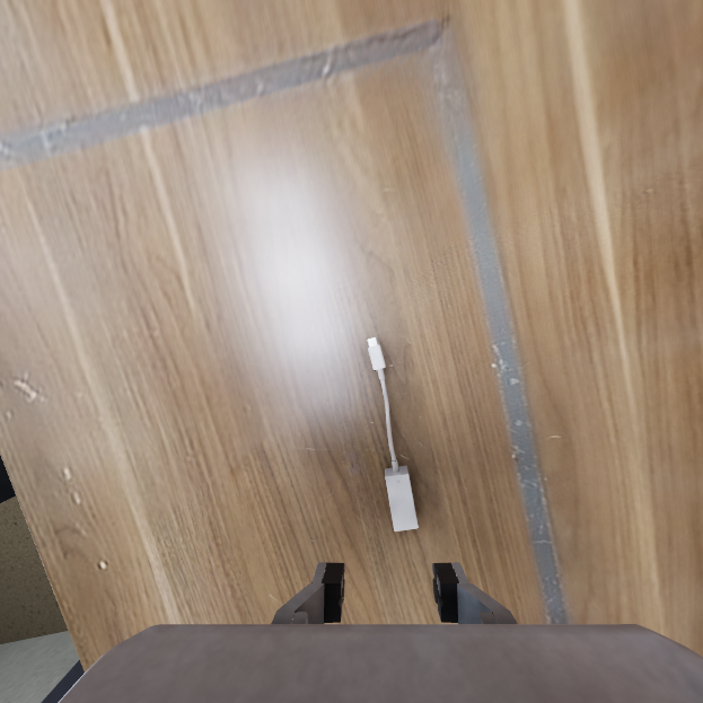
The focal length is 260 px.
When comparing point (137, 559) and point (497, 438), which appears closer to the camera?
point (497, 438)

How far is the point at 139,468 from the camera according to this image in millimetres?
252

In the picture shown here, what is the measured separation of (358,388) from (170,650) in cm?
16.5

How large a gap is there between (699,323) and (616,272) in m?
0.084

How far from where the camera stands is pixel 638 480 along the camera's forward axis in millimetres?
206

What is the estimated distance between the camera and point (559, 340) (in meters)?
0.204

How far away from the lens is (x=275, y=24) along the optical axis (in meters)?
0.210

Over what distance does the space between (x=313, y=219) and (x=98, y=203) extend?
0.574ft

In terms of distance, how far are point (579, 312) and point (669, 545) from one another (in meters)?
0.234

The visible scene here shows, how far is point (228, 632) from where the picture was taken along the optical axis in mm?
96

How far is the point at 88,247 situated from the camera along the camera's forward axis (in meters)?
0.240

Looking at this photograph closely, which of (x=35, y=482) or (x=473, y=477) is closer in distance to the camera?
(x=473, y=477)

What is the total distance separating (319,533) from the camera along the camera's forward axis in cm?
24.0

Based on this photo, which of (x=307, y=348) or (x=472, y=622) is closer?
(x=472, y=622)

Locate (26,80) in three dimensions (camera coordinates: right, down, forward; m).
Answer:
(-0.249, -0.210, 0.234)

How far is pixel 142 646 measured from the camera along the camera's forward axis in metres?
0.095

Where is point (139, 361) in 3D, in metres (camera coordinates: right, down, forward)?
(-0.178, 0.010, 0.244)
